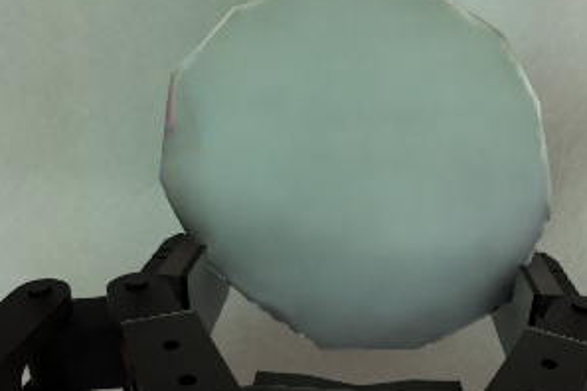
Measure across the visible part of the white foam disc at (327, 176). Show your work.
Actual size: about 7.9 cm
Edge pixels: (195, 243), (527, 78)
Apparent size = sqrt((527 - 195)^2 + (243 - 78)^2) = 371 px
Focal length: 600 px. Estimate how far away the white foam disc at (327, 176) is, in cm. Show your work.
Distance from the camera = focal length * actual size / apparent size = 600 * 7.9 / 371 = 12.8 cm
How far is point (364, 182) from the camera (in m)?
0.124
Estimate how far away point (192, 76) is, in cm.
11.9
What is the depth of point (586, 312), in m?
0.106
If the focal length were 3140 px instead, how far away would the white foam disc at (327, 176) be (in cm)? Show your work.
Distance from the camera = focal length * actual size / apparent size = 3140 * 7.9 / 371 = 66.9 cm
